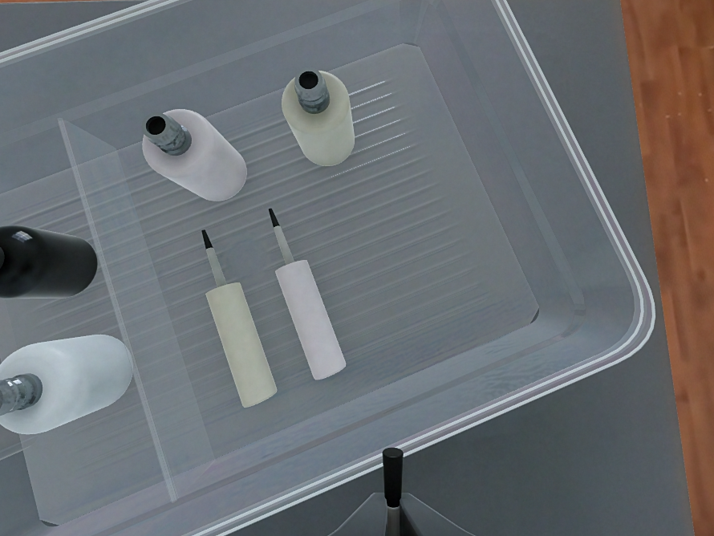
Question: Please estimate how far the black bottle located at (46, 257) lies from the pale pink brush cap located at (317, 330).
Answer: 12 centimeters

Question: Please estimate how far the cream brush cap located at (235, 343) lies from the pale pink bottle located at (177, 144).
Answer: 9 centimeters

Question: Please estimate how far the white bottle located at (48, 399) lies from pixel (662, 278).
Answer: 120 centimeters

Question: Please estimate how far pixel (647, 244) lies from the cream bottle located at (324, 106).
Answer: 18 centimeters

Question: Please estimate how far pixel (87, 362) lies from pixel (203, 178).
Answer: 9 centimeters

